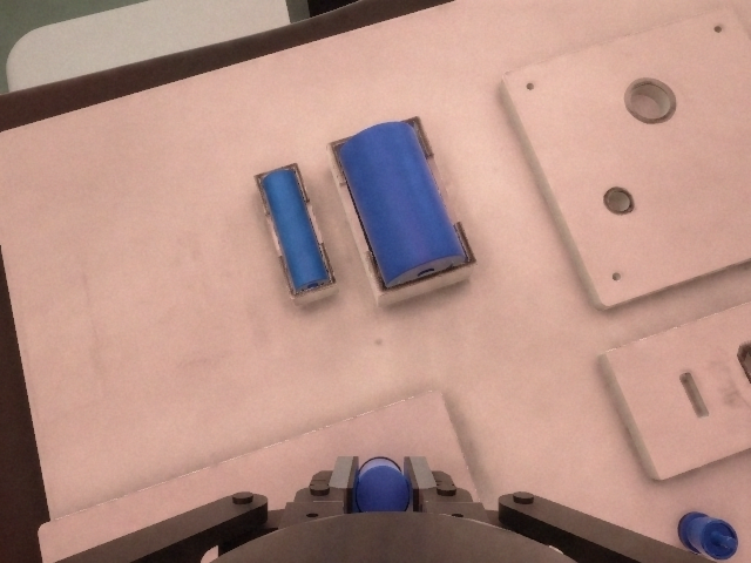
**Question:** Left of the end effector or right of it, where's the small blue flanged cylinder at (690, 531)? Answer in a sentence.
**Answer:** From the hand's current position, the small blue flanged cylinder at (690, 531) is to the right.

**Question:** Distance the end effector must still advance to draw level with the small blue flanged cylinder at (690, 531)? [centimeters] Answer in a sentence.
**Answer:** The along-axis distance from the fingertips to the small blue flanged cylinder at (690, 531) works out to 3 cm.

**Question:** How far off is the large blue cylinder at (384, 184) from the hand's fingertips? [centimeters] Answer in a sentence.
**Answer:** The large blue cylinder at (384, 184) sits 11 cm from the gripper's fingertips.

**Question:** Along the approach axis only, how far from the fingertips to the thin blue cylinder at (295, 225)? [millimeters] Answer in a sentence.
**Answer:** The fingertips would draw level with the thin blue cylinder at (295, 225) after a forward move of 43 mm.

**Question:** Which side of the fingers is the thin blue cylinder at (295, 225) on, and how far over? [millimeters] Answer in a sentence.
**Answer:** The left/right displacement of the thin blue cylinder at (295, 225) relative to the tool tip is 34 mm left.

